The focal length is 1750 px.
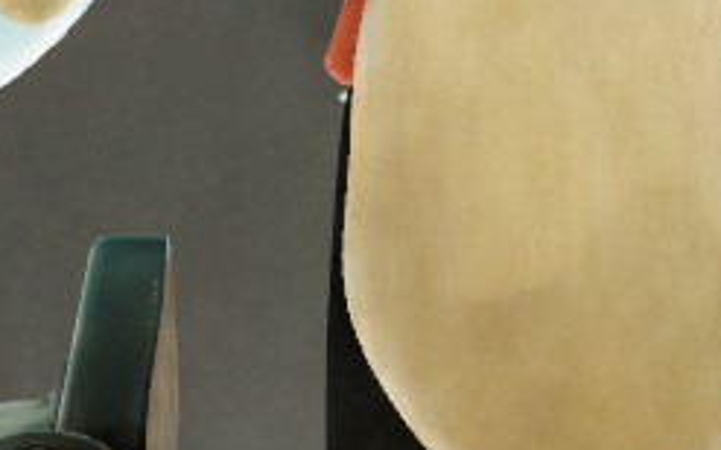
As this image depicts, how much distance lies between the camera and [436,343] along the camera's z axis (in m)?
0.229

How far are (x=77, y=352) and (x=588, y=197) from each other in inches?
4.44

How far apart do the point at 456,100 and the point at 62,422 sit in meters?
0.123

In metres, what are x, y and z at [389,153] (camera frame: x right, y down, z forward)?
(0.004, -0.010, 0.236)

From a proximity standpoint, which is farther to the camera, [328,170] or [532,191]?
[328,170]

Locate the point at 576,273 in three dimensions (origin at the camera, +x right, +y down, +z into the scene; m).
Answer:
(0.028, 0.006, 0.231)

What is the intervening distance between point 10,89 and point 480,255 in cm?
37.3

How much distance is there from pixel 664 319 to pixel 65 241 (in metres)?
0.442

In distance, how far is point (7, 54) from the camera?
208 mm

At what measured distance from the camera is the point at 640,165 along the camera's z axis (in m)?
0.233

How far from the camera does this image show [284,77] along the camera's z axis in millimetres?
571

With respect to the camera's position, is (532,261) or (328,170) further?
(328,170)

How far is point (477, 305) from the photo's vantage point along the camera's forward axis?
0.757 feet

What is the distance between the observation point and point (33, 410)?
0.131 meters

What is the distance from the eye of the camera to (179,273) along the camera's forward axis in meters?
0.656

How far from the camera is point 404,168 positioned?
23.6 cm

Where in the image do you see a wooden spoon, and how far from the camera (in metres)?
(629, 162), 0.234 metres

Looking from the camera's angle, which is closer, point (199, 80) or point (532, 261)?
point (532, 261)
